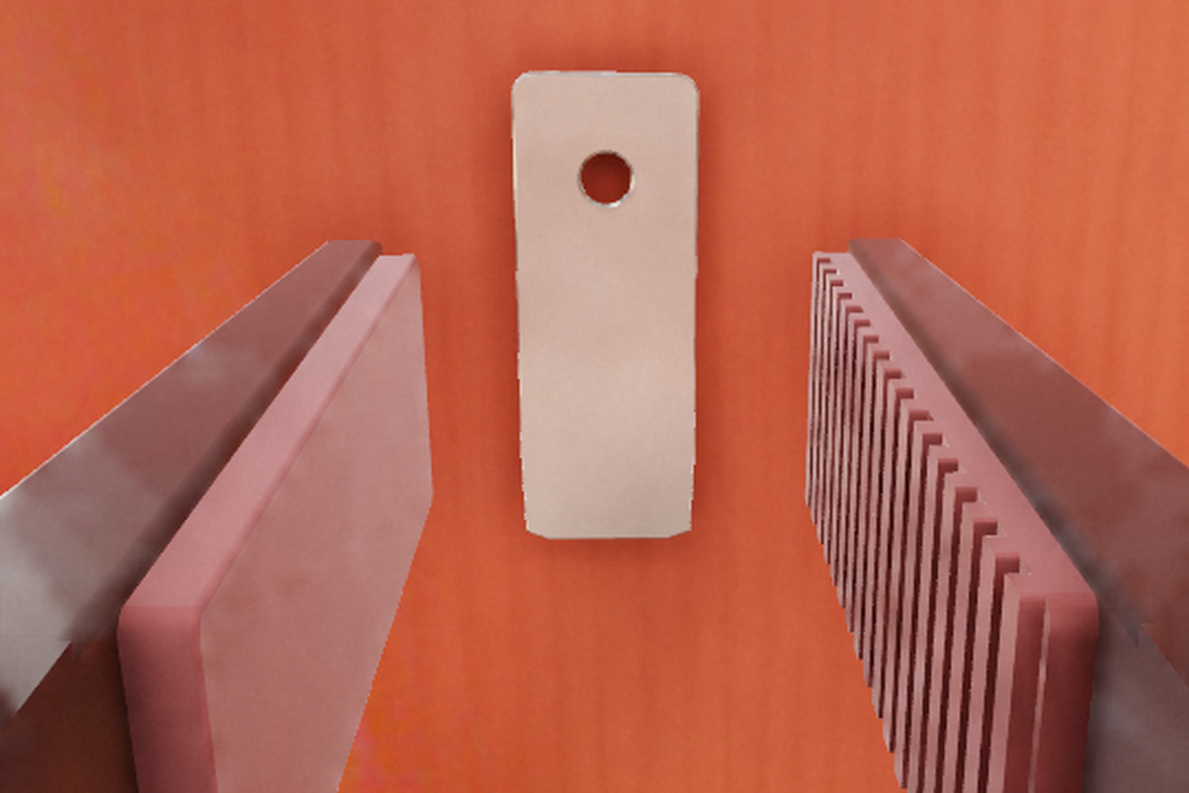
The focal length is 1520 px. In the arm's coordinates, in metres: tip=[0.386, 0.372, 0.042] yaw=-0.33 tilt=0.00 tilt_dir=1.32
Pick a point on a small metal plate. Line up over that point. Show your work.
Small metal plate: at (619, 448)
Going straight down, the gripper lands at: (618, 303)
Offset right in the picture ≈ 0.000 m
Offset up in the picture ≈ -0.016 m
Picture right, in the arm's axes = (cos(yaw), sin(yaw)) = (cos(-0.33), sin(-0.33)) = (0.946, -0.324)
Picture up, in the arm's axes = (-sin(yaw), cos(yaw)) = (0.324, 0.946)
Move = offset right * picture right + offset up * picture up = 0.000 * (0.946, -0.324) + (-0.016) * (0.324, 0.946) = (-0.005, -0.015) m
Target = tip + move = (0.386, 0.372) + (-0.005, -0.015) = (0.381, 0.357) m
Length of the move = sqrt((-0.005)^2 + (-0.015)^2) = 0.016 m
Lined up before the move (within 0.02 m)? 0.016 < 0.02, so yes
